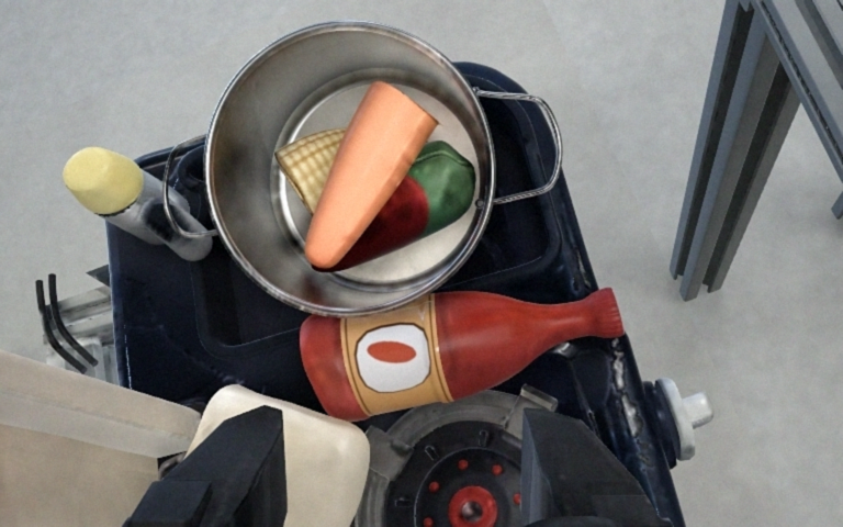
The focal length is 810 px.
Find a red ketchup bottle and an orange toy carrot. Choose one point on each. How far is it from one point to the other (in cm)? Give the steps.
Red ketchup bottle: pixel (369, 366), depth ≈ 25.5 cm
Orange toy carrot: pixel (366, 163), depth ≈ 27.3 cm
Gap across the image ≈ 6.6 cm
Depth gap = 27.3 − 25.5 = 1.8 cm
Distance = √(gap across the image² + depth gap²) = √(6.6² + 1.8²) = 6.8 cm
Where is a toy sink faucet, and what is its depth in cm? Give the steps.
Pixel: (120, 192)
Edge pixels: (125, 230), (154, 177)
Span in pixels = √((154 − 125)² + (230 − 177)²) = 60 px
True span ≈ 2.3 cm
Distance = focal length × true span ÷ span in pixels = 810 × 2.3 ÷ 60 = 31.0 cm
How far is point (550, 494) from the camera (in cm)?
14.3
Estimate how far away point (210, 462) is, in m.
0.151
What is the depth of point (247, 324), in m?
0.335
